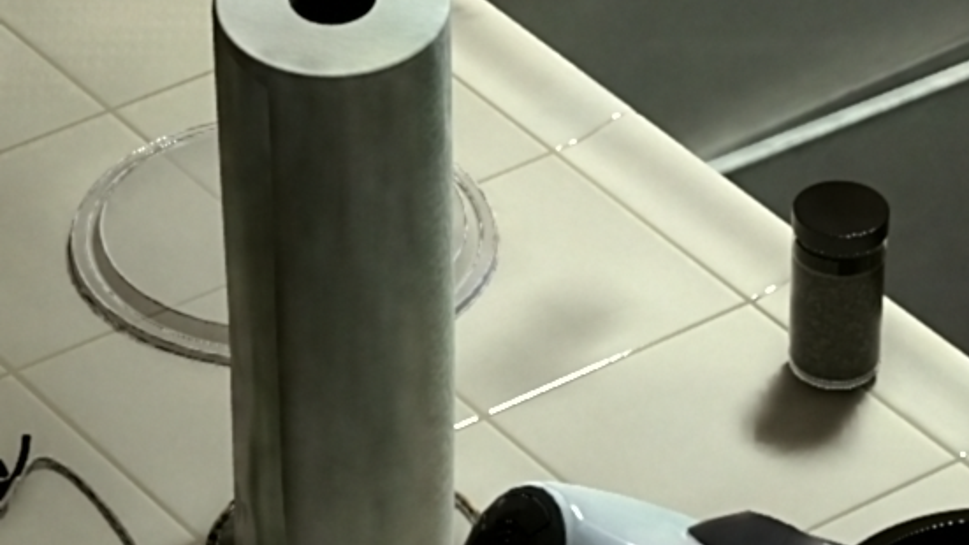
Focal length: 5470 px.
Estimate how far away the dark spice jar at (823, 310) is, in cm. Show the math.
Real size ~ 4.2 cm
Endpoints: (789, 309), (882, 314)
Size in pixels = sqrt((882 - 789)**2 + (314 - 309)**2) = 93 px
Distance from the camera = focal length * real size / size in pixels = 5470 * 4.2 / 93 = 247.0 cm
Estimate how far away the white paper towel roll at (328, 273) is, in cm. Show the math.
Real size ~ 9.5 cm
Endpoints: (225, 275), (453, 272)
Size in pixels = sqrt((453 - 225)**2 + (275 - 272)**2) = 228 px
Distance from the camera = focal length * real size / size in pixels = 5470 * 9.5 / 228 = 227.9 cm
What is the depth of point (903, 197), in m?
3.235
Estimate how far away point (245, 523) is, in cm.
234.5
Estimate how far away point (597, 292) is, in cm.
255.8
